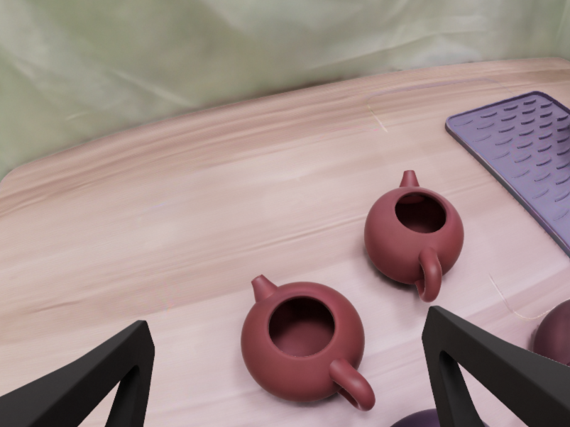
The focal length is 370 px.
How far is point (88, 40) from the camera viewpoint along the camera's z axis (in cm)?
34.7

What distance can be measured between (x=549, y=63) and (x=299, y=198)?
0.57 meters

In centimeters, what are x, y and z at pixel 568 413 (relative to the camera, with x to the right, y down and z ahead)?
(4.9, 3.3, 4.4)

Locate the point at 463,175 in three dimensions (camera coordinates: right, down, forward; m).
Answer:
(0.187, -0.040, 0.359)

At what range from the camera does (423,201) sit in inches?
12.11

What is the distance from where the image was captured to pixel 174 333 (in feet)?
0.89

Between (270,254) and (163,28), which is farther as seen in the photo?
(163,28)

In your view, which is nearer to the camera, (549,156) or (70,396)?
(70,396)

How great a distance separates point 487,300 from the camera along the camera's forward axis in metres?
0.27

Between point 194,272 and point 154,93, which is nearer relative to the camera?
point 194,272

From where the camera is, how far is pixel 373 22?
0.43m

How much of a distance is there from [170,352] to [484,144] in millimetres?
384

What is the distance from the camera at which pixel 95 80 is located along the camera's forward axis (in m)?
0.39

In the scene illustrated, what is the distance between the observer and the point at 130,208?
1.191 feet

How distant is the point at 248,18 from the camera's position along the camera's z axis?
1.254 feet

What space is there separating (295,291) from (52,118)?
0.38 m

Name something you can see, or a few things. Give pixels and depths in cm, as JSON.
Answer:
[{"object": "red teapot", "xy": [404, 240], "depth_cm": 25.4}]

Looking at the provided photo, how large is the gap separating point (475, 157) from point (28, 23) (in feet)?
1.68
